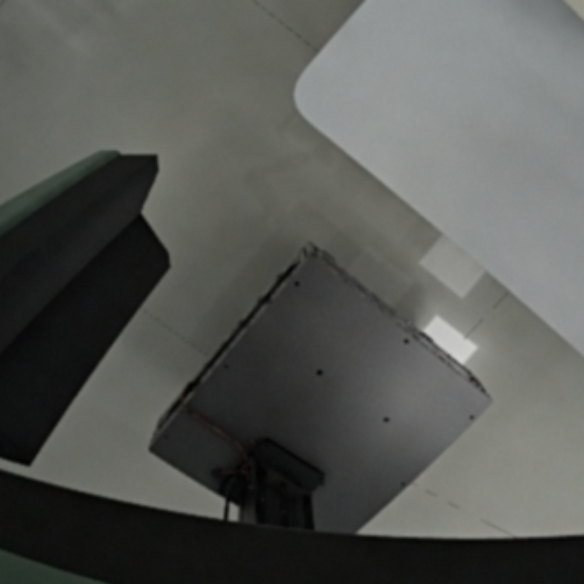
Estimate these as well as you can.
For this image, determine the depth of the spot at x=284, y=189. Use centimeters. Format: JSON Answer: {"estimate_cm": 135.0}
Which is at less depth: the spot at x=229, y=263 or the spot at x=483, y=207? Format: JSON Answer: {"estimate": "spot at x=483, y=207"}
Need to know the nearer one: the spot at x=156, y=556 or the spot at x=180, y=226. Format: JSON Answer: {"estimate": "spot at x=156, y=556"}
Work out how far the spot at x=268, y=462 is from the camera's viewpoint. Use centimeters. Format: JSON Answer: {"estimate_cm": 115.1}
